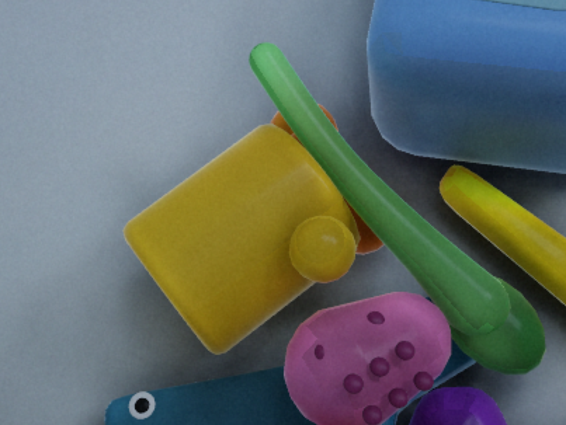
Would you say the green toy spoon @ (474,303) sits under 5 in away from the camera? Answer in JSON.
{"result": false}
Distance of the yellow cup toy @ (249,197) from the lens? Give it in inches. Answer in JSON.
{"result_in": 8.0}
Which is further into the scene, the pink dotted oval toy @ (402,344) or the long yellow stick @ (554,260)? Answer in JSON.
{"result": "long yellow stick"}
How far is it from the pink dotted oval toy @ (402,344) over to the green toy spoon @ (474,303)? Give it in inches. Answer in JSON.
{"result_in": 0.9}
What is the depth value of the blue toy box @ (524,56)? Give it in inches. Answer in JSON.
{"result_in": 7.7}
